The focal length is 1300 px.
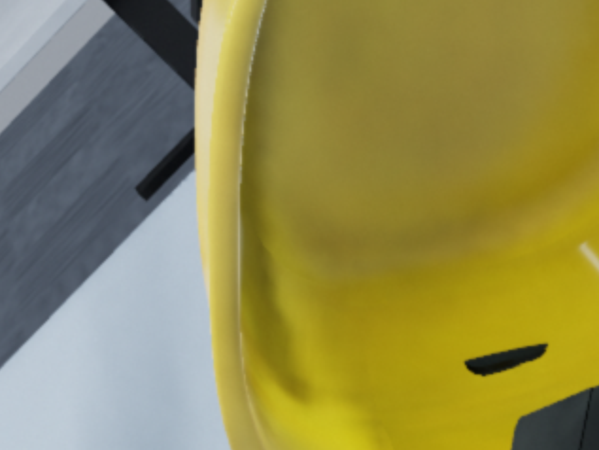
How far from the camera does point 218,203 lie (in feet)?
0.37

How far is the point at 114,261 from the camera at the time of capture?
0.89 metres

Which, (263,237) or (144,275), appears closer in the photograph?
(263,237)

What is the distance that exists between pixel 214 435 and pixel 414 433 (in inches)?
17.65

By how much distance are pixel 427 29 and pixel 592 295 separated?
0.148 feet

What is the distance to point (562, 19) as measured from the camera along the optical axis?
0.17 metres

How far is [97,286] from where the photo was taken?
2.874 feet

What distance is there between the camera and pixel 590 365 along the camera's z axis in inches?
6.82

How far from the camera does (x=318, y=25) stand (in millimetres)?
153

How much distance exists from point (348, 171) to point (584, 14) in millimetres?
36

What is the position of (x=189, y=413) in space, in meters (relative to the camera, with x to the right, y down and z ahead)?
(-0.054, 0.092, 0.635)

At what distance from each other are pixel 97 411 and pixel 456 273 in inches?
22.41

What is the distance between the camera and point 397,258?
0.569ft

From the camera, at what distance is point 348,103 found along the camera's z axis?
0.16m

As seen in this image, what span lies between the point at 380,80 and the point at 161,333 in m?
0.58

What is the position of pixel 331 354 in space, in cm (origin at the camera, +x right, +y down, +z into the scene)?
(0.4, 1.6, 16.2)

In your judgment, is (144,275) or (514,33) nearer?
(514,33)

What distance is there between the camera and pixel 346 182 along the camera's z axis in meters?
0.17

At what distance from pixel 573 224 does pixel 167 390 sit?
50.9cm

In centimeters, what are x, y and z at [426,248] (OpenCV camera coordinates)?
(1.7, 0.3, 17.5)
